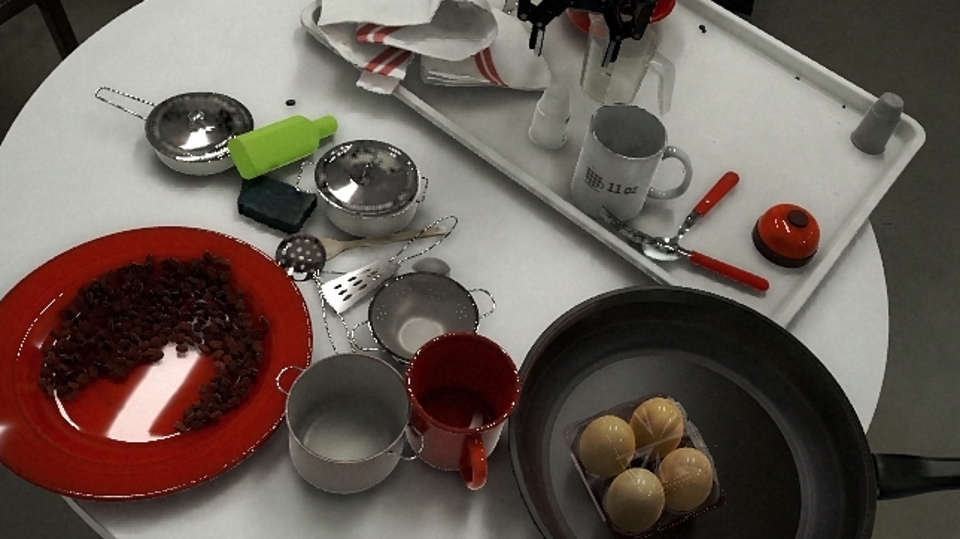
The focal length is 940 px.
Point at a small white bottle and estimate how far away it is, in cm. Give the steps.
Pixel: (555, 122)
Opposite edges: (542, 148), (563, 84)
Apparent span = √((563 - 542)² + (148 - 84)²) = 67 px
Real span ≈ 7.7 cm
Distance = focal length × real span / apparent span = 940 × 7.7 / 67 = 108.0 cm
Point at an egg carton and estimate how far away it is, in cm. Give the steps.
Pixel: (629, 460)
Opposite edges: (619, 403), (672, 526)
Apparent span = √((672 - 619)² + (526 - 403)²) = 134 px
Real span ≈ 10.3 cm
Distance = focal length × real span / apparent span = 940 × 10.3 / 134 = 72.3 cm
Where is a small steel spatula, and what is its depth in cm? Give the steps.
Pixel: (377, 271)
Opposite edges: (329, 300), (451, 231)
Apparent span = √((451 - 329)² + (300 - 231)²) = 140 px
Real span ≈ 14.1 cm
Distance = focal length × real span / apparent span = 940 × 14.1 / 140 = 94.7 cm
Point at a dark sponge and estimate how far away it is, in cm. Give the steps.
Pixel: (273, 201)
Opposite edges: (240, 191), (310, 216)
Apparent span = √((310 - 240)² + (216 - 191)²) = 74 px
Real span ≈ 7.0 cm
Distance = focal length × real span / apparent span = 940 × 7.0 / 74 = 88.9 cm
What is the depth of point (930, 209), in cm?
220.8
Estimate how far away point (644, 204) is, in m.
1.02
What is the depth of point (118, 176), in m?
0.92
